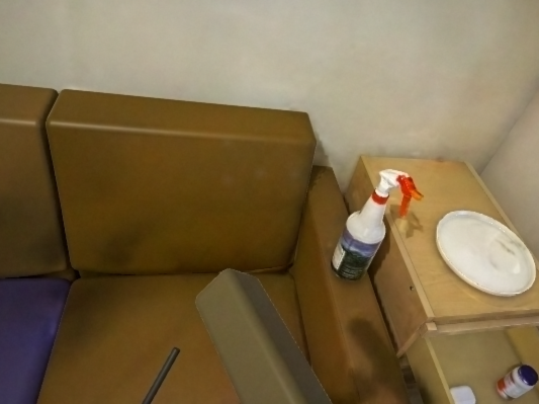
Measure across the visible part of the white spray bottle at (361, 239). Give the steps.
Physical span ≈ 8.4 cm
Edge pixels: (342, 230), (379, 247)
Apparent span = √((379 − 342)² + (247 − 230)²) = 41 px
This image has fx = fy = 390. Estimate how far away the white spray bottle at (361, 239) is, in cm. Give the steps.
Depth = focal length × physical span ÷ apparent span = 390 × 8.4 ÷ 41 = 79.9 cm
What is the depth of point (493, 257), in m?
1.002
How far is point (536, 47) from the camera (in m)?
1.069
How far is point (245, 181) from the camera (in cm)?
97.5
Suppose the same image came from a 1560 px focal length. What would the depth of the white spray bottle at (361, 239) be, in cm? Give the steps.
Depth = focal length × physical span ÷ apparent span = 1560 × 8.4 ÷ 41 = 319.6 cm
